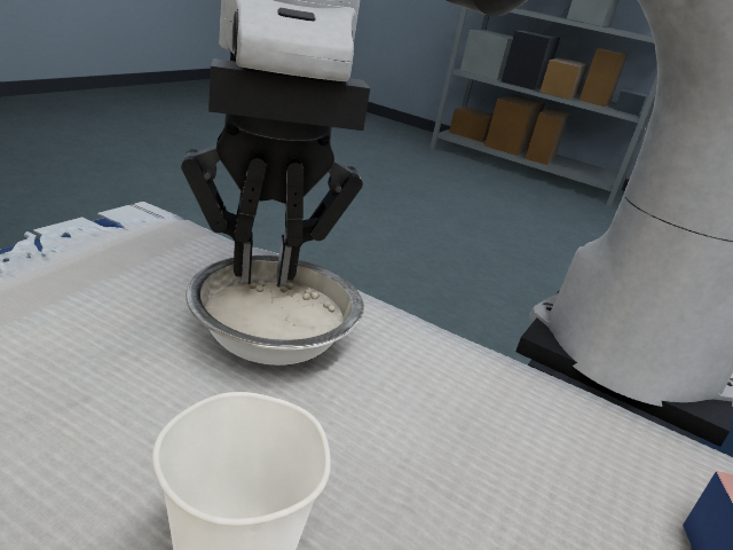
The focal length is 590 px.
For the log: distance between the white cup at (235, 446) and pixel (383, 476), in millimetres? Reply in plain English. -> They're about 113 mm apart.
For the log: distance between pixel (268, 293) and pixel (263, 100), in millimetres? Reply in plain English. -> They're about 193 mm apart.
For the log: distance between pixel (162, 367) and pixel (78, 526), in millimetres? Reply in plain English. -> They're about 135 mm apart.
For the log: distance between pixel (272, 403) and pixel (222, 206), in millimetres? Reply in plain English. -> They're about 211 mm apart.
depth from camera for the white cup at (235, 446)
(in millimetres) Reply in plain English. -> I'd say 296 mm.
